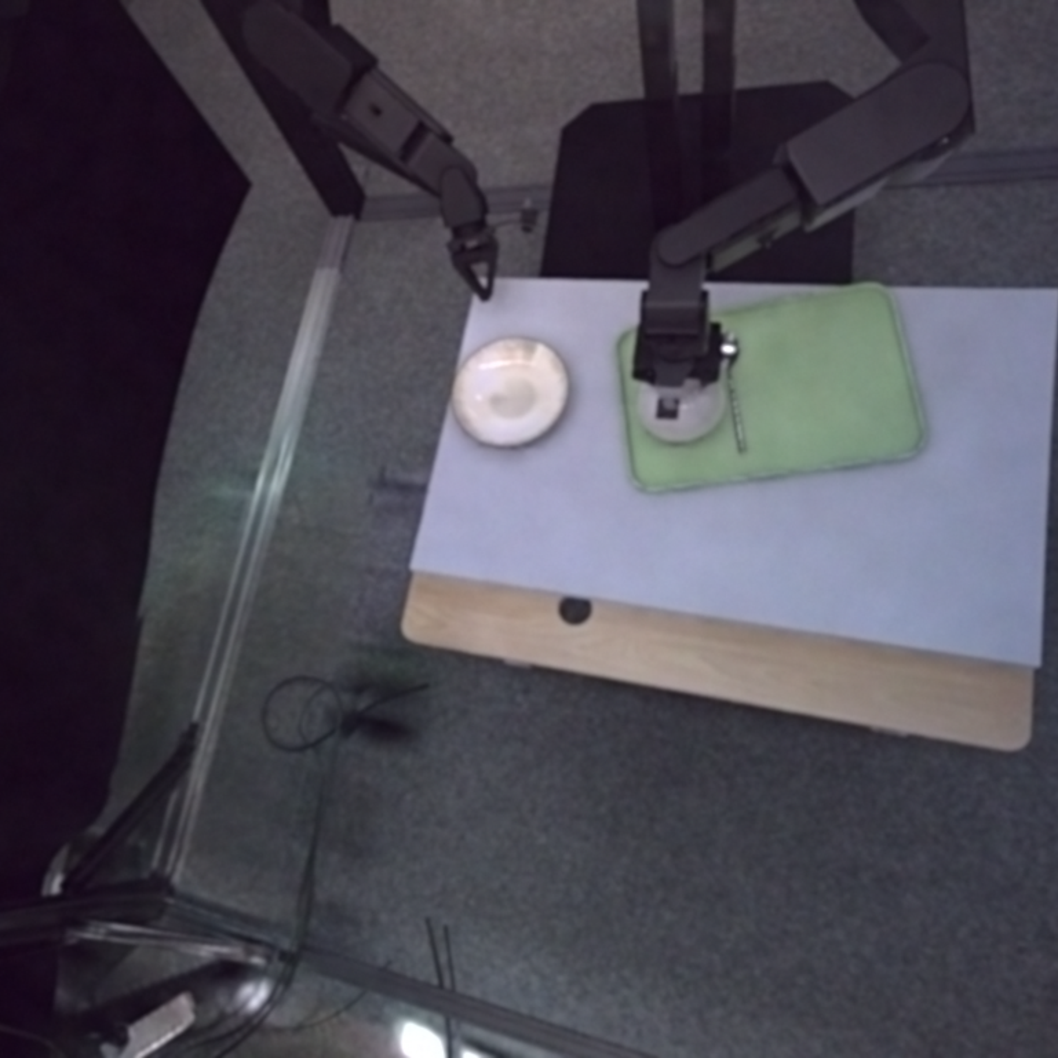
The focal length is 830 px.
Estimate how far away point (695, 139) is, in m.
1.770
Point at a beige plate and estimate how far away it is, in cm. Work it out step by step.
Pixel: (528, 386)
Edge pixels: (452, 392), (568, 392)
Size in pixels = 568 - 452 = 116 px
Real size ≈ 17.9 cm
Distance = focal length · real size / size in pixels = 830 · 17.9 / 116 = 128.1 cm
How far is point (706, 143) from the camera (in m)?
1.485
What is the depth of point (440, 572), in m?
1.242
